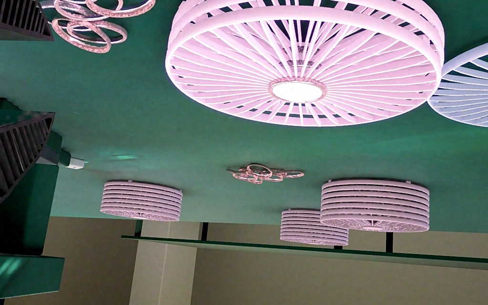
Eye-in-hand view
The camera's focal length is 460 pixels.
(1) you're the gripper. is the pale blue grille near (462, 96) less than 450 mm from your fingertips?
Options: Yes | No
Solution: Yes
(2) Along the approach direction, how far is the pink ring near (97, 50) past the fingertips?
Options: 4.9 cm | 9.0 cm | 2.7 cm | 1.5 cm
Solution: 9.0 cm
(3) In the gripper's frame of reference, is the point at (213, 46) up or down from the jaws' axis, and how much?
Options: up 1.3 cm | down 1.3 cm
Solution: up 1.3 cm
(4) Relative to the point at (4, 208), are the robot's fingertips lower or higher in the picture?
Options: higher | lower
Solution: higher
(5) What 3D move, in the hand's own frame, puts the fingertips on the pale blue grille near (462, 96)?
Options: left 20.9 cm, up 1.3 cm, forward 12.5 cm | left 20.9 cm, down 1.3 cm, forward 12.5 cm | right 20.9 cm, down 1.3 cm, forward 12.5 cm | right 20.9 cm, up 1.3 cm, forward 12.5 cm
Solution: right 20.9 cm, down 1.3 cm, forward 12.5 cm
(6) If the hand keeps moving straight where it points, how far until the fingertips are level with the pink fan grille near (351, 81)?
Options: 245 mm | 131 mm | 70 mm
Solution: 70 mm
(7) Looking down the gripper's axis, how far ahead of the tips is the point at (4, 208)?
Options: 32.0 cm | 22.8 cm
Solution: 32.0 cm
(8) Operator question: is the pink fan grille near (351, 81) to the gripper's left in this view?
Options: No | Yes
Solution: No
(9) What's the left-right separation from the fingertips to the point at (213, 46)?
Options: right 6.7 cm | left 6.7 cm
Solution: right 6.7 cm
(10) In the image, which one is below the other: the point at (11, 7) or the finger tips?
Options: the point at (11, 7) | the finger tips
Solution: the finger tips
